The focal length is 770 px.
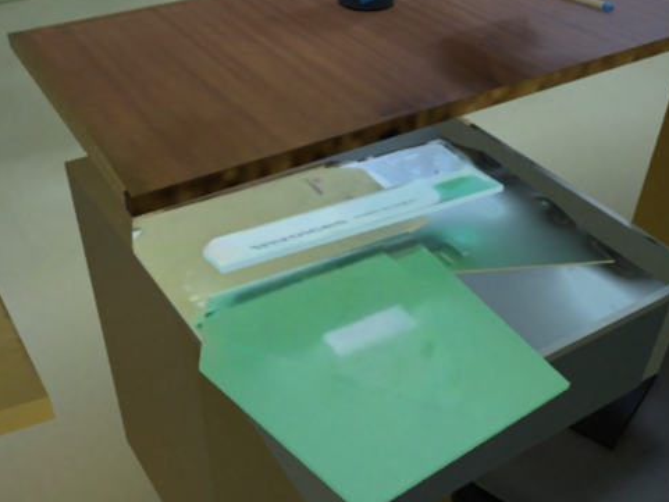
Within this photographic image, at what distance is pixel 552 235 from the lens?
28.16 inches

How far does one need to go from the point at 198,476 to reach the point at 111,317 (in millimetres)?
282

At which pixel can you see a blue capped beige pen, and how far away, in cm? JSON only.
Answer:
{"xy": [590, 2], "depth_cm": 111.3}

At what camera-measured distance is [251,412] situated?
0.53m

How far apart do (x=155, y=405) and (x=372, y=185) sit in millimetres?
514

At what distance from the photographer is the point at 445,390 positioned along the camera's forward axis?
55.1 cm

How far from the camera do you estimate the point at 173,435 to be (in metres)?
1.05

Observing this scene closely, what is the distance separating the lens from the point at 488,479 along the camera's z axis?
1169 millimetres

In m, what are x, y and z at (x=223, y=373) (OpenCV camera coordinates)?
(-0.080, 0.088, 0.551)

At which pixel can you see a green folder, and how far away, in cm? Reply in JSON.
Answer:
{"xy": [353, 334], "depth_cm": 59.0}

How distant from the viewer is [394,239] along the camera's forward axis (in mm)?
686

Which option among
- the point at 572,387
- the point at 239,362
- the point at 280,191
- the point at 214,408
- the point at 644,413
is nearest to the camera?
the point at 239,362

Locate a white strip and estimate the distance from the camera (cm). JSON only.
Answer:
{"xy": [358, 216], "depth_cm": 68.8}

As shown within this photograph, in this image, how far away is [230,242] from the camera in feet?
2.15

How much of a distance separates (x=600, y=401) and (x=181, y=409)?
0.50 m

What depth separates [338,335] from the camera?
588mm

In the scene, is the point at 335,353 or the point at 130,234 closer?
the point at 335,353

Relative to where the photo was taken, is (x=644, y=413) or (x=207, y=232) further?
(x=644, y=413)

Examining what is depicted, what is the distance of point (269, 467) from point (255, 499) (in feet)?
0.18

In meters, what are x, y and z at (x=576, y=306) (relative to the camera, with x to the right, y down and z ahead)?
(0.201, 0.046, 0.640)
